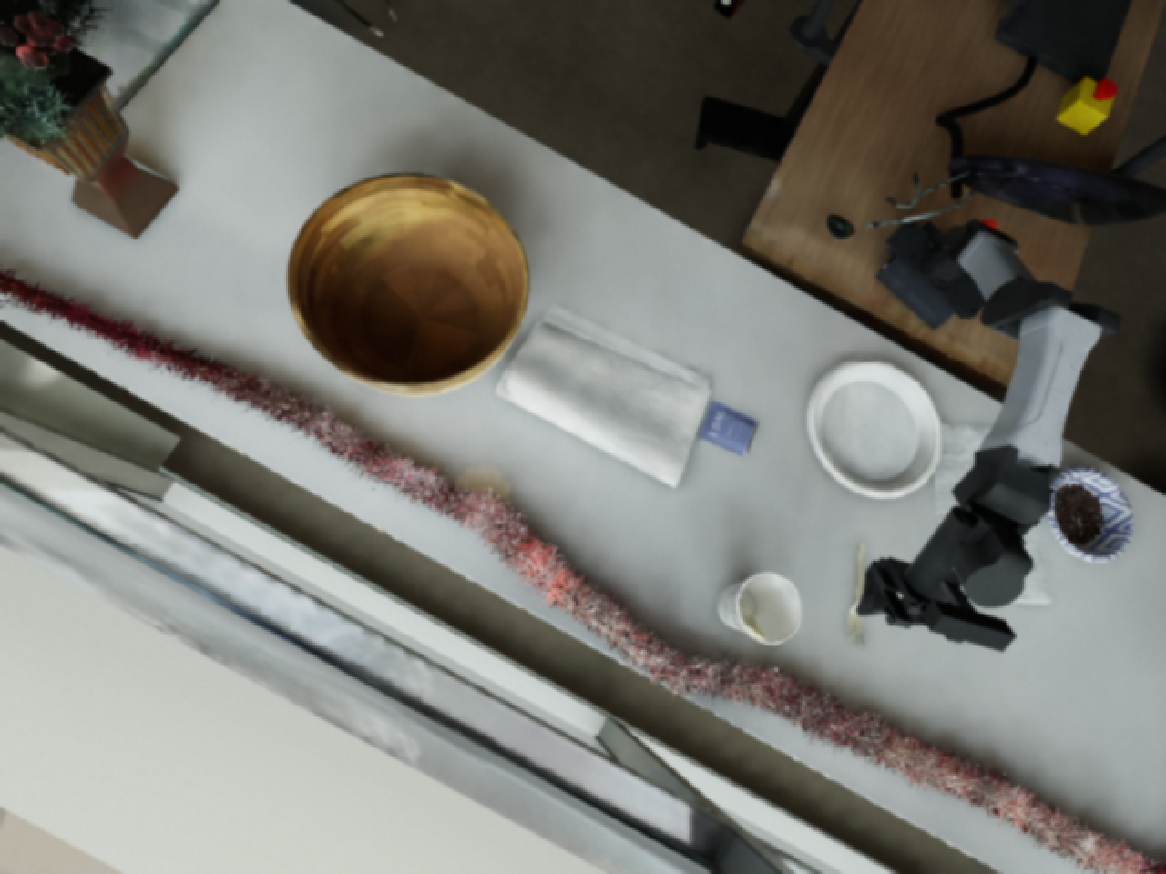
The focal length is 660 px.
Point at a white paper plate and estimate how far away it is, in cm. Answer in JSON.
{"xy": [873, 405], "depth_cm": 106.4}
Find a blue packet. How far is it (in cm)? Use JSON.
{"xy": [729, 425], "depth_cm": 101.4}
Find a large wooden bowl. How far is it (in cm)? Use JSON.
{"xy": [423, 323], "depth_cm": 97.4}
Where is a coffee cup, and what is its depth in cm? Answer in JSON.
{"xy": [773, 619], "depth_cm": 90.3}
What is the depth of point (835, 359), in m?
1.075
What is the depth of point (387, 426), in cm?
94.4
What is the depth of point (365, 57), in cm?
107.8
